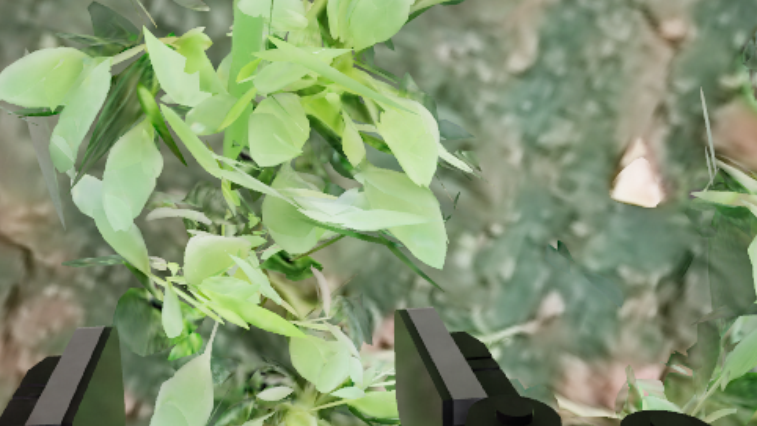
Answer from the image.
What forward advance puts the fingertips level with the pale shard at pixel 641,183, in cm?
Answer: 9.2 centimeters
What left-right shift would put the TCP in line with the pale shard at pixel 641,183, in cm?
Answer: right by 11.4 centimeters
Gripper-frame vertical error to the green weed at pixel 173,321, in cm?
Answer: down by 1.8 centimeters
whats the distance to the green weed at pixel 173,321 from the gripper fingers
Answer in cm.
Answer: 7.3 centimeters
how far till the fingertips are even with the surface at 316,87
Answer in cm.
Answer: 8.5 centimeters
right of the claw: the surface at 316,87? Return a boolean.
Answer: true
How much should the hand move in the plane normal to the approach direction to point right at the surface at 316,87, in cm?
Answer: right by 1.7 centimeters; up by 4.2 centimeters
